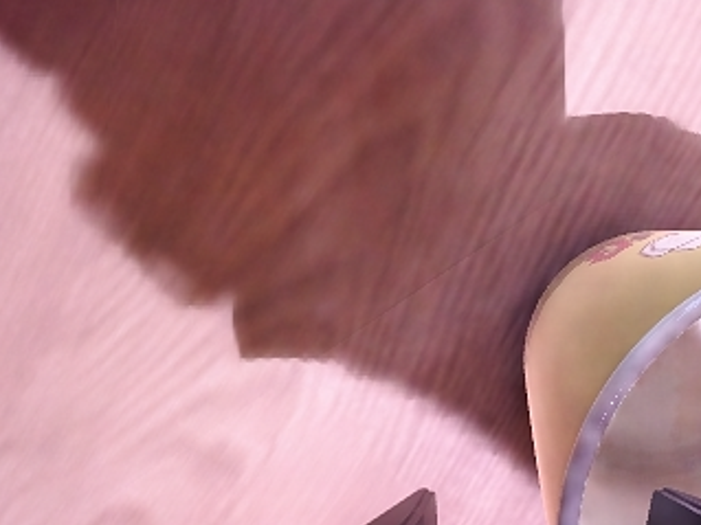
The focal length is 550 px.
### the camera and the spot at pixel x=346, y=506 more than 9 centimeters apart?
yes

